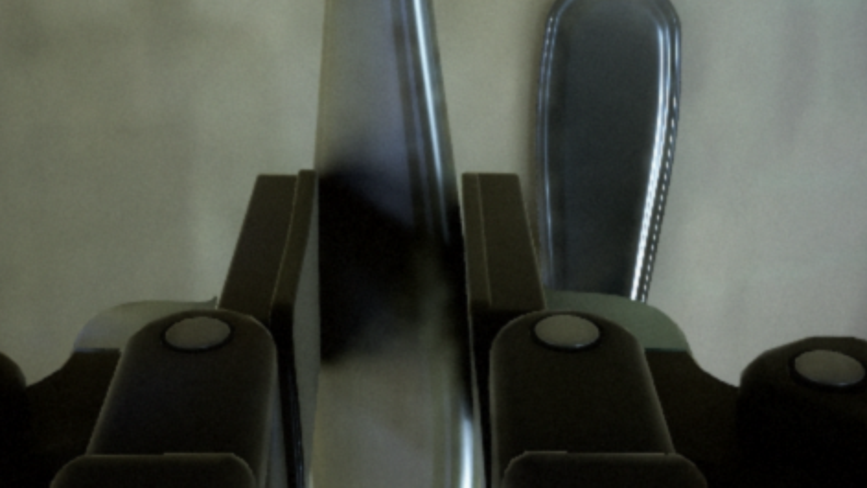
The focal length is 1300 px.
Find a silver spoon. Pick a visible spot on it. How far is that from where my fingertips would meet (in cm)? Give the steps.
Where the fingertips would meet: pixel (389, 258), depth ≈ 14.7 cm
Silver spoon: pixel (586, 34), depth ≈ 19.7 cm
Ahead = object depth − fingertip depth = 19.7 − 14.7 = 5.0 cm
Right of the fingertips ≈ 2.9 cm
Down from the fingertips ≈ -2.9 cm
Total distance = √(ahead² + right² + down²) = √(5.0² + 2.9² + (-2.9)²) = 6.5 cm
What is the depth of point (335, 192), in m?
0.140
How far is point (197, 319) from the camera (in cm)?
10.2
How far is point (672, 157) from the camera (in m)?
0.200
